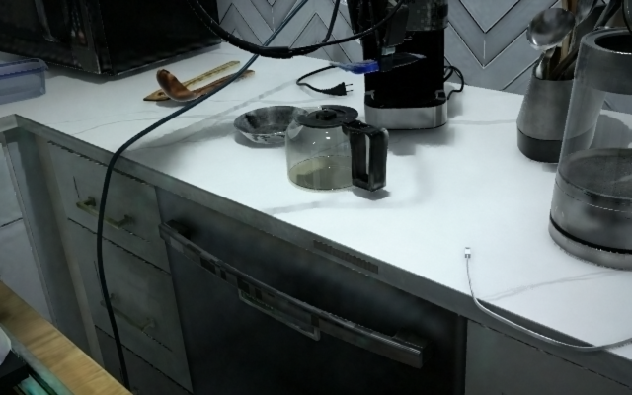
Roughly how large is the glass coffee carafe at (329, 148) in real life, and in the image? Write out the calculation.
Real span ≈ 15.0 cm
Edge pixels: (285, 148), (388, 148)
Apparent span = 388 - 285 = 103 px
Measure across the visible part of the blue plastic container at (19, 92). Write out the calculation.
Real span ≈ 5.3 cm
Edge pixels: (20, 76), (24, 99)
Apparent span = √((24 - 20)² + (99 - 76)²) = 23 px
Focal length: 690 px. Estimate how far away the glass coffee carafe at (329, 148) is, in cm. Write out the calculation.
Depth = focal length × real span / apparent span = 690 × 15.0 / 103 = 100.5 cm
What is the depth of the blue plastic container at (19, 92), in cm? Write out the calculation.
Depth = focal length × real span / apparent span = 690 × 5.3 / 23 = 159.0 cm
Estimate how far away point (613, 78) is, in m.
0.696
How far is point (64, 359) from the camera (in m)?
0.986
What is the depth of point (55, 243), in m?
1.599
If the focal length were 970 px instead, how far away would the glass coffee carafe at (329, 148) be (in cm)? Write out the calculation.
Depth = focal length × real span / apparent span = 970 × 15.0 / 103 = 141.3 cm
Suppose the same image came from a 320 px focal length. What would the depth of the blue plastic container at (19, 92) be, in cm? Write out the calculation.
Depth = focal length × real span / apparent span = 320 × 5.3 / 23 = 73.7 cm
